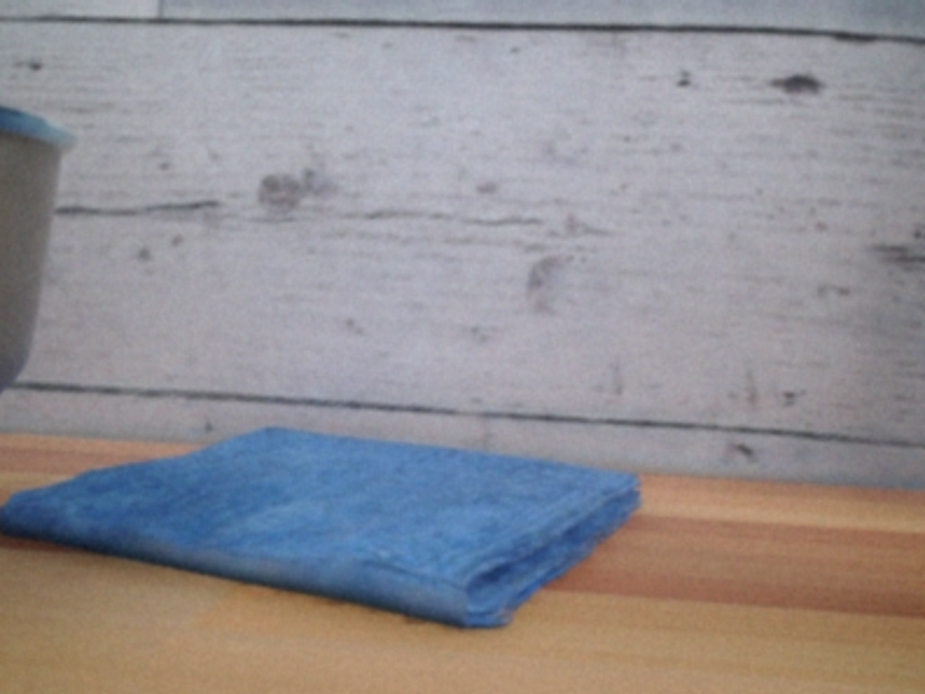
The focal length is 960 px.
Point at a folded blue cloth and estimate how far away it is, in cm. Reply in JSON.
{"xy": [423, 557], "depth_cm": 15.4}
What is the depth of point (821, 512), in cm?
23.0
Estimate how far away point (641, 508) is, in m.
0.227
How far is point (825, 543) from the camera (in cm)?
20.2
